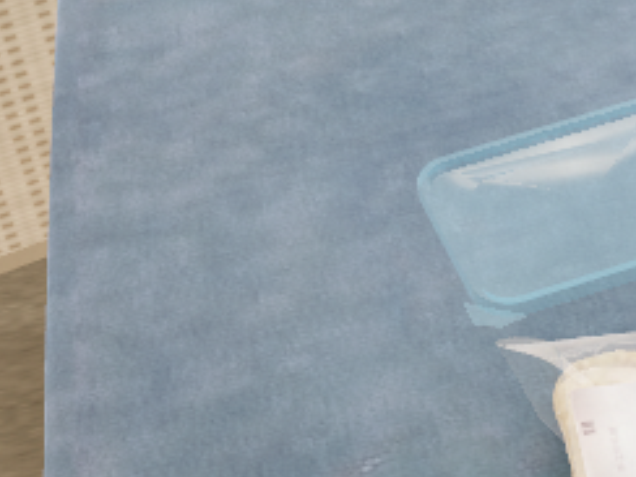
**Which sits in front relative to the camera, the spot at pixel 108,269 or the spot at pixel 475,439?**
the spot at pixel 475,439

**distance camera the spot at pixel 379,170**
about 31.7 in

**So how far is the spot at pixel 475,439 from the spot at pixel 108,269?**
about 8.4 in

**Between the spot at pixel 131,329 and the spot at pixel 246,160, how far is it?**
about 4.9 in

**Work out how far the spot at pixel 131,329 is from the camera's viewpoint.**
about 29.4 in

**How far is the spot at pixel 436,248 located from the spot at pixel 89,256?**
about 6.5 in

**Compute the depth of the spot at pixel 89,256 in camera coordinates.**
about 31.1 in

